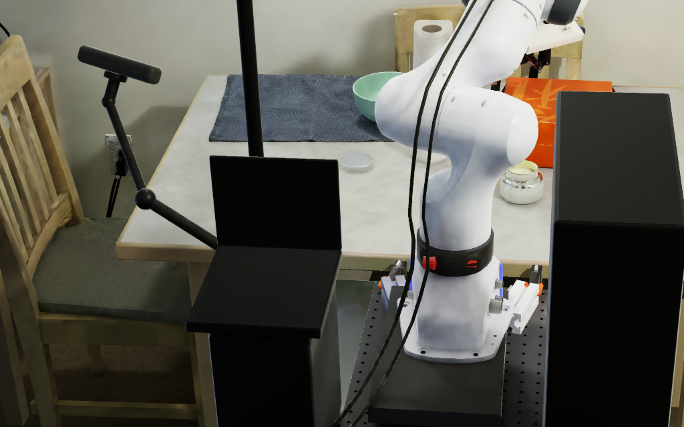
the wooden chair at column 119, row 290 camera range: 10 feet
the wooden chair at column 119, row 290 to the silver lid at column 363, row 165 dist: 2 feet
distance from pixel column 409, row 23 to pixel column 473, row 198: 4 feet
